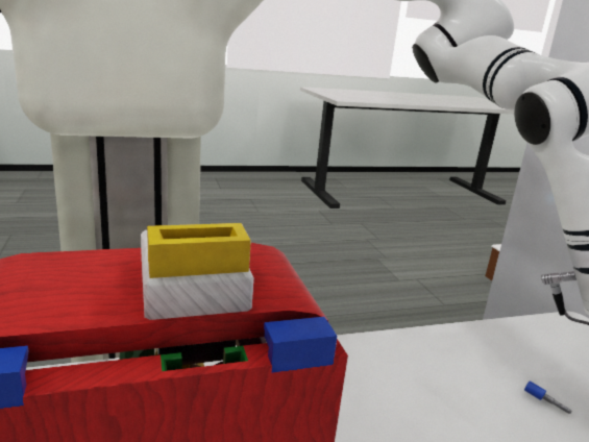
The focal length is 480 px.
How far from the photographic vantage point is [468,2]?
1.816ft

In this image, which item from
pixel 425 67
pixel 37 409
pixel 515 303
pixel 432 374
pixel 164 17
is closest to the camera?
pixel 37 409

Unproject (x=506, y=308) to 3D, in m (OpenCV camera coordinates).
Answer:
(0.398, 0.164, 0.906)

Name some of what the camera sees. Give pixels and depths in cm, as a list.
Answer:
- linchpin [533,390]: 51.8 cm

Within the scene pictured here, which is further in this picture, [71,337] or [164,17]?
[164,17]

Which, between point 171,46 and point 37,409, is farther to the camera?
point 171,46

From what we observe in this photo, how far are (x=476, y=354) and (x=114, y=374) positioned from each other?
0.519 metres

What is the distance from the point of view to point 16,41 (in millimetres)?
446

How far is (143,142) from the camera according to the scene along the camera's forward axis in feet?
2.205

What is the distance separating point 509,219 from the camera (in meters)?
0.894

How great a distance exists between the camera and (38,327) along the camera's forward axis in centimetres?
16.9

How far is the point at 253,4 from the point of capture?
1.660 ft

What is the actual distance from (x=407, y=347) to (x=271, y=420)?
0.429m

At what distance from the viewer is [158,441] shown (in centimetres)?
17.8

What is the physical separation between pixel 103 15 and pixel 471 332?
0.567 meters

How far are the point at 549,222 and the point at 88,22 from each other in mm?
735

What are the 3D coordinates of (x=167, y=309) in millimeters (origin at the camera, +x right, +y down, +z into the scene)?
(-48, 34, 181)

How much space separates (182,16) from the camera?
466 millimetres
